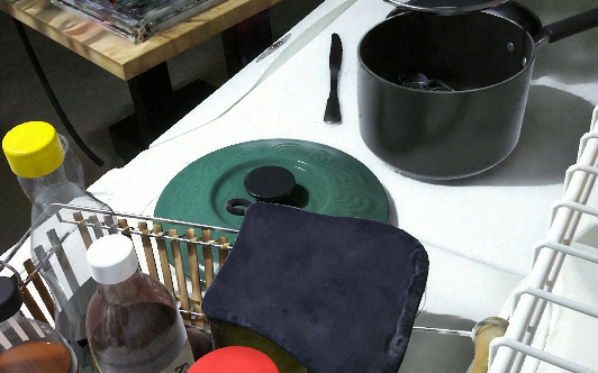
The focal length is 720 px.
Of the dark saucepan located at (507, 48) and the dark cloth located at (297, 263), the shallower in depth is the dark cloth.
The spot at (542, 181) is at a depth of 0.766 meters.
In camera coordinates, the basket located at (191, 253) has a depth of 0.617 meters.
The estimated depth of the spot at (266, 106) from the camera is 0.920 meters.
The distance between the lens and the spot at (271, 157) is 0.779 meters.
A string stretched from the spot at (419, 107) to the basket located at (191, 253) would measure 0.270 meters.
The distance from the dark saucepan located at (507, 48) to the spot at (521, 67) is 0.033 meters.
